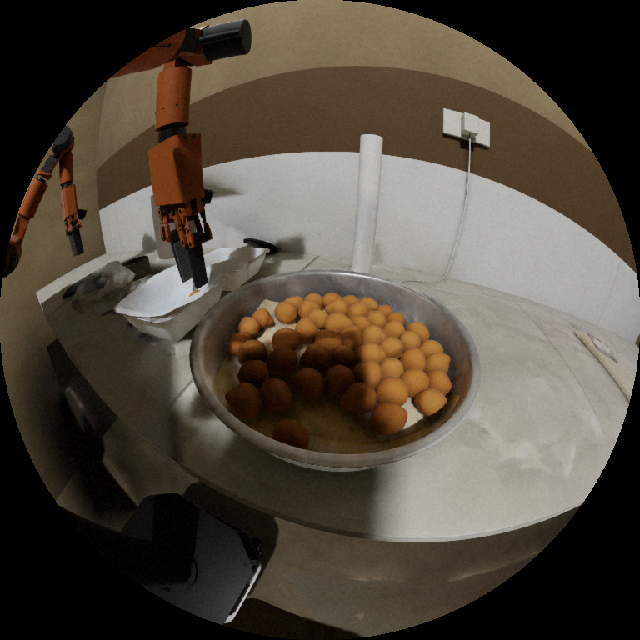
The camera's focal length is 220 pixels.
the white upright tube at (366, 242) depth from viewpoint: 42.5 cm
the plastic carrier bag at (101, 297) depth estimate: 26.6 cm
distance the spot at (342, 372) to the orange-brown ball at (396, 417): 5.8 cm
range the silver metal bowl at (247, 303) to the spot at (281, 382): 13.1 cm
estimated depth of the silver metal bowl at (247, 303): 26.3 cm
